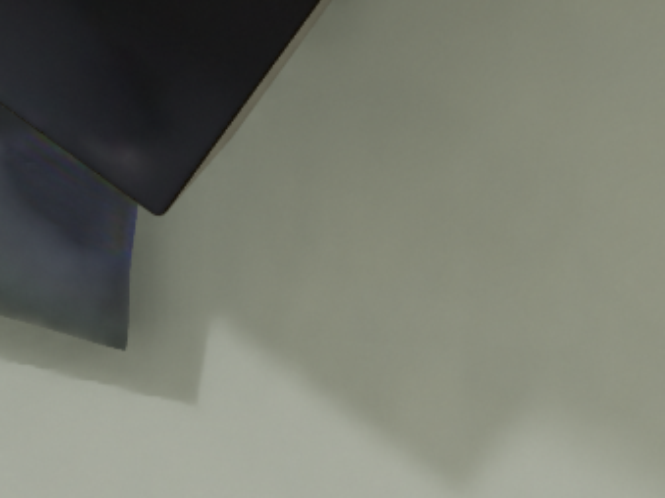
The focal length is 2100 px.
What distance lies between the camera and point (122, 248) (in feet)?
1.661

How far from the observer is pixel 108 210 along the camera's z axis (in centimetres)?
50.1

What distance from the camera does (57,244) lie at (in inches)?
19.60

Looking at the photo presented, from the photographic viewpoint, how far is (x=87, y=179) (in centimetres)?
49.5

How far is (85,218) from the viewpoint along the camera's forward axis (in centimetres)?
49.8

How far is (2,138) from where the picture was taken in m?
0.486

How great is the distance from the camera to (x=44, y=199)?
1.621 ft

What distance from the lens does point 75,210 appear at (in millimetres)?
497

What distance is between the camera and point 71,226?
0.498m
